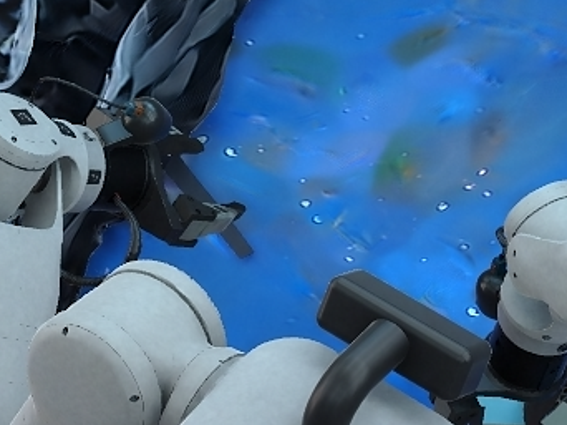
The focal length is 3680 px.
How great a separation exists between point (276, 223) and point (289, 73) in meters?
0.19

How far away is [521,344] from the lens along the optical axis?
3.06m

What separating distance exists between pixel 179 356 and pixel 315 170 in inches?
35.07

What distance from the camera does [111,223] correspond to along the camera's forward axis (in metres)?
3.51

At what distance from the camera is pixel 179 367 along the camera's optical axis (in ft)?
8.89

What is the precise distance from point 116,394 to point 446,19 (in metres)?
1.10

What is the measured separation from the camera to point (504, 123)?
11.889 feet

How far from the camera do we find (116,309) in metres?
2.72

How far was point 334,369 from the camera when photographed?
8.453ft

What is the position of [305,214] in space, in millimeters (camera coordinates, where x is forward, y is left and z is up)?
(3554, -22, -2)

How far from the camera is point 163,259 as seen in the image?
351.9 cm

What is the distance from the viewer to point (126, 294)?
8.978 ft

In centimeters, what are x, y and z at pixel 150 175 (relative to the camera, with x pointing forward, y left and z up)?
(314.7, 11.4, 3.2)

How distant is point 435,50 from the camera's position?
3680mm

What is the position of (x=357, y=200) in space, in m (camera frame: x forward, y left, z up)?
(3.565, -0.071, 0.012)
